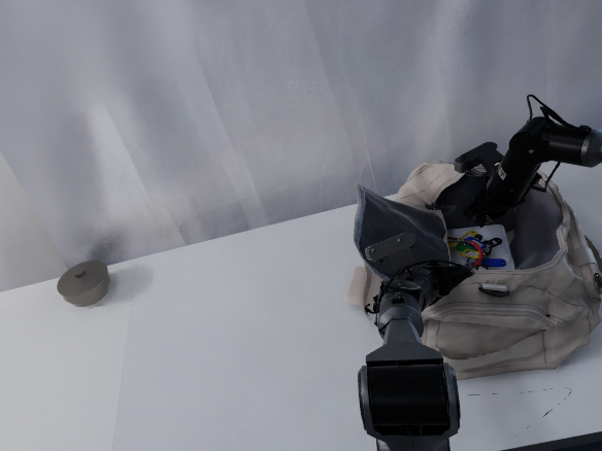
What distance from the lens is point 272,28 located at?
1420 mm

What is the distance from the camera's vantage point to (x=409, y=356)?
0.714 meters

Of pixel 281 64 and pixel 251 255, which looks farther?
pixel 251 255

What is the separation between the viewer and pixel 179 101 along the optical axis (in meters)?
1.485

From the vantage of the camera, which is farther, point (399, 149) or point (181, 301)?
point (399, 149)

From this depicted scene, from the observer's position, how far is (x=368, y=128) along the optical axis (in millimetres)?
1594

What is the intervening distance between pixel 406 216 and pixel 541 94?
0.554 metres

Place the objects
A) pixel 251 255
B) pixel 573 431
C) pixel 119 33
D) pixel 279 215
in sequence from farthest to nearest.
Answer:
pixel 279 215
pixel 251 255
pixel 119 33
pixel 573 431

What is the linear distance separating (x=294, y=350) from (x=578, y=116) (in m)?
0.920

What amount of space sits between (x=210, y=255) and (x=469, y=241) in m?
0.625

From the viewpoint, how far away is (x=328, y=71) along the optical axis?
1.493 metres

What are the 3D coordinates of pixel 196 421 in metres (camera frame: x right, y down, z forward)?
(-0.199, 0.371, 1.215)

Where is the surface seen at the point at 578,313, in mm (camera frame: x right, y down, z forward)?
(447, 142, 1128)

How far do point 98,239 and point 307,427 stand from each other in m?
0.819

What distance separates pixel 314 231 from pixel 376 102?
0.343 meters

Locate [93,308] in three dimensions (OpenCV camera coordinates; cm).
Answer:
(-51.2, 20.5, 154.7)

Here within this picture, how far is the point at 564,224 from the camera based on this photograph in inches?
47.28

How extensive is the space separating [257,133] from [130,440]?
0.756 meters

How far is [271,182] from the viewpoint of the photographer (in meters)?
1.646

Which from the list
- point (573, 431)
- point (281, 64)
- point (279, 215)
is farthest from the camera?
point (279, 215)

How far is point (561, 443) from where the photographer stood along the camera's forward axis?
1.072 metres

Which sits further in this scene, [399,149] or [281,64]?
[399,149]

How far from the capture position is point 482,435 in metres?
1.093
